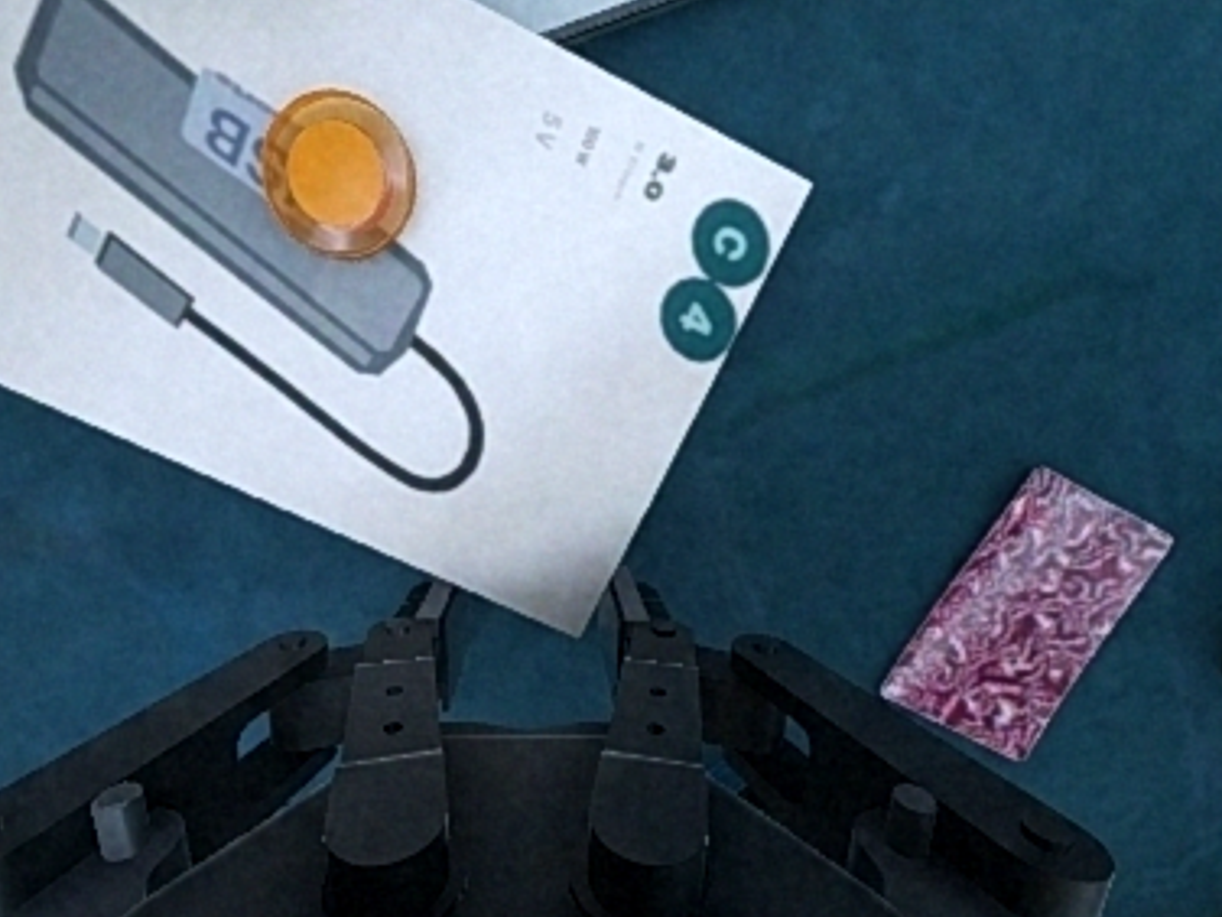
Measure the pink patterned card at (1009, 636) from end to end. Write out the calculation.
Actual span ≈ 8.8 cm
Edge pixels: (947, 728), (1103, 500)
Span in the image = √((1103 - 947)² + (728 - 500)²) = 276 px
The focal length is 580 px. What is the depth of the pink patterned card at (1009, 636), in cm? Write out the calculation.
Depth = focal length × actual span / span in the image = 580 × 8.8 / 276 = 18.5 cm
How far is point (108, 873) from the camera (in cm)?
6.8
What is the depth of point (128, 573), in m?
0.191
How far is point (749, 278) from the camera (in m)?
0.121
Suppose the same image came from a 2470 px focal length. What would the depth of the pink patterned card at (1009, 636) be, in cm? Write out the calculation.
Depth = focal length × actual span / span in the image = 2470 × 8.8 / 276 = 78.8 cm
